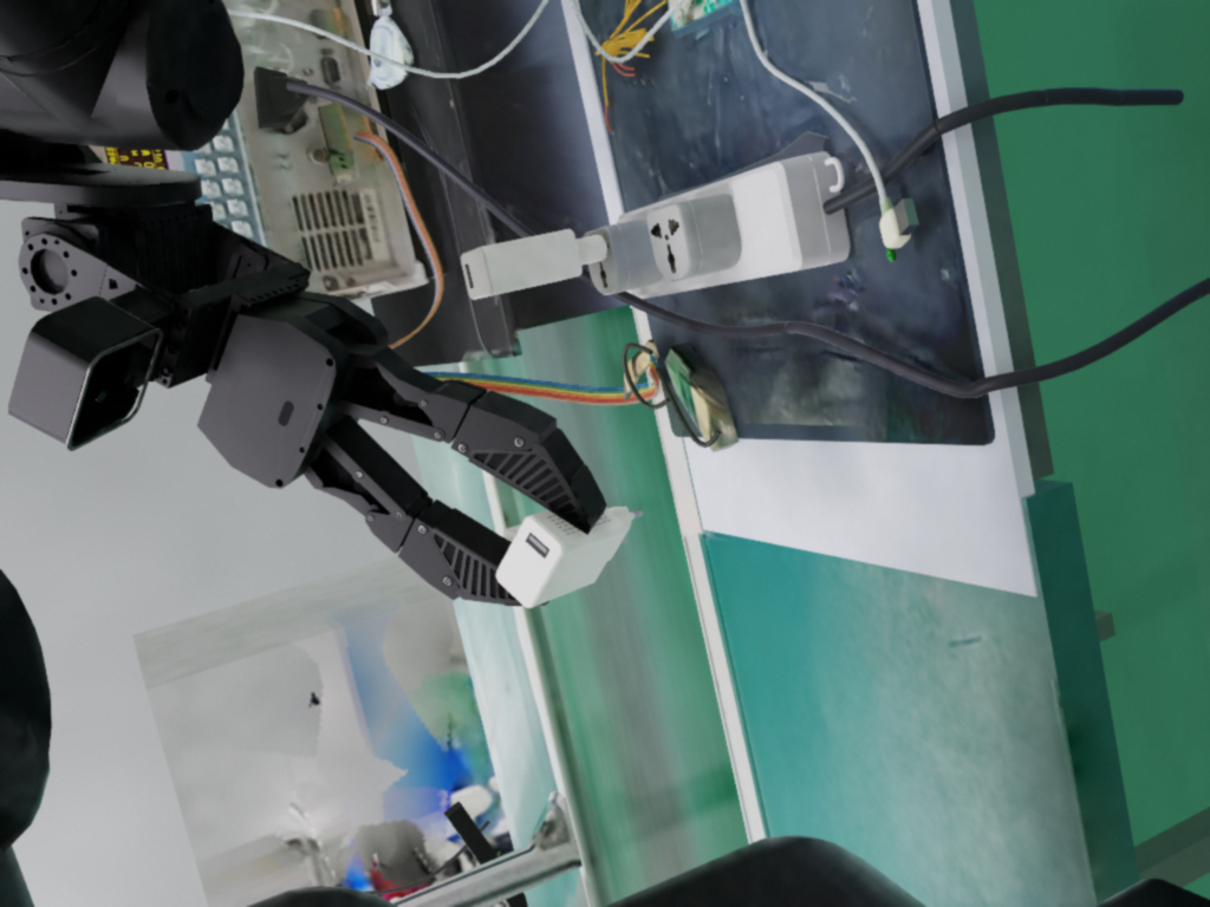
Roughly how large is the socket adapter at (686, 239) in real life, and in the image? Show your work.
Physical size ≈ 4.5 cm
Edge pixels: (652, 247), (738, 228)
Size in pixels = √((738 − 652)² + (247 − 228)²) = 88 px
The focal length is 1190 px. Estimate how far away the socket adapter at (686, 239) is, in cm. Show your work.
Distance from the camera = focal length × physical size ÷ size in pixels = 1190 × 4.5 ÷ 88 = 60.9 cm
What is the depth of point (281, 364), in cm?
53.5
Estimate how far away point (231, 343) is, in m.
0.538
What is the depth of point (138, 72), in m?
0.504
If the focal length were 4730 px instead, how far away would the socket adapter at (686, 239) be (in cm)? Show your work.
Distance from the camera = focal length × physical size ÷ size in pixels = 4730 × 4.5 ÷ 88 = 241.9 cm
